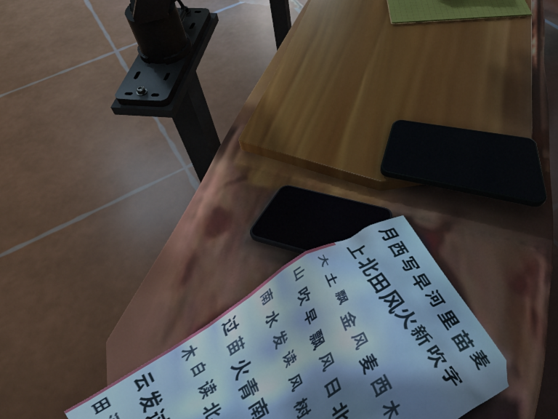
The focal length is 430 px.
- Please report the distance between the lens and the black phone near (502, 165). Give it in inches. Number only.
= 17
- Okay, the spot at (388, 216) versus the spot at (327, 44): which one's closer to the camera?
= spot at (388, 216)
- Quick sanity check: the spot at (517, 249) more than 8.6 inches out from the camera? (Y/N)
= Y.
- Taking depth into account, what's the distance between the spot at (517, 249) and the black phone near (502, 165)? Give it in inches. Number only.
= 3
